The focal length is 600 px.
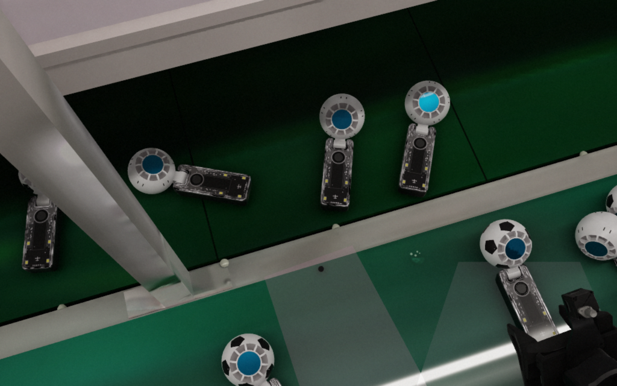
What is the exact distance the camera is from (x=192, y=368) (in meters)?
0.78

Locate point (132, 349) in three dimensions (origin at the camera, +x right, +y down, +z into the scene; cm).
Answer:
(-23.2, 20.6, 79.2)

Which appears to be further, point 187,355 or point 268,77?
point 268,77

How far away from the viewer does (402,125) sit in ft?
3.02

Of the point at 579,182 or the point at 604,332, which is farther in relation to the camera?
the point at 579,182

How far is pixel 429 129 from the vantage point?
887mm

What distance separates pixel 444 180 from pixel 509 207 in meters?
0.10

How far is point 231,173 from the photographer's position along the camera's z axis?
860 mm

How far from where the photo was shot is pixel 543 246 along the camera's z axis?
844 millimetres

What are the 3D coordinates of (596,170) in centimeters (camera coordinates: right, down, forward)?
(42.7, -3.3, 88.8)

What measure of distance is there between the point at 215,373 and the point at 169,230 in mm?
213

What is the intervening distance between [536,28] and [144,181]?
674 millimetres

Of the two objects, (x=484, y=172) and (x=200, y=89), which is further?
(x=200, y=89)

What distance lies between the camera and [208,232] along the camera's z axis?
0.86 metres

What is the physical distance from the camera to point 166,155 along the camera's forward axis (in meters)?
0.85

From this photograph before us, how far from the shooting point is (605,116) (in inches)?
36.47

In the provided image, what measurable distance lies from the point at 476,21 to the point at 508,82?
12.6 centimetres

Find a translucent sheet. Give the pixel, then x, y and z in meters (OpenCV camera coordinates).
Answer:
(334,332), at (0.034, 0.184, 0.797)

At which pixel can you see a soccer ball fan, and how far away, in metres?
[245, 360], 0.727 metres
